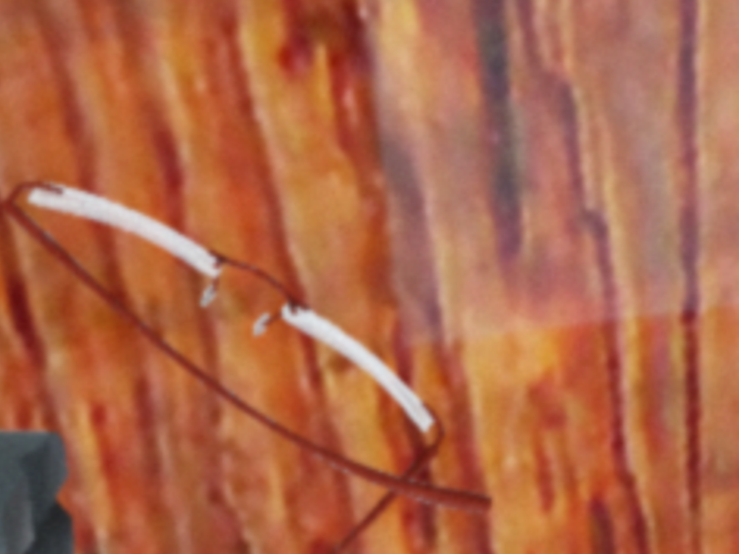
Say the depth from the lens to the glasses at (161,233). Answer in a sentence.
From the lens, the glasses at (161,233) are about 0.355 m away.
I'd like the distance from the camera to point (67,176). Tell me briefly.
The distance from the camera to point (67,176) is 0.371 m.
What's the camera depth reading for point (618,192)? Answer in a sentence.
Seen from the camera, point (618,192) lies at a depth of 0.378 m.
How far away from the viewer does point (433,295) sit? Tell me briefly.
Point (433,295) is at a depth of 0.384 m.
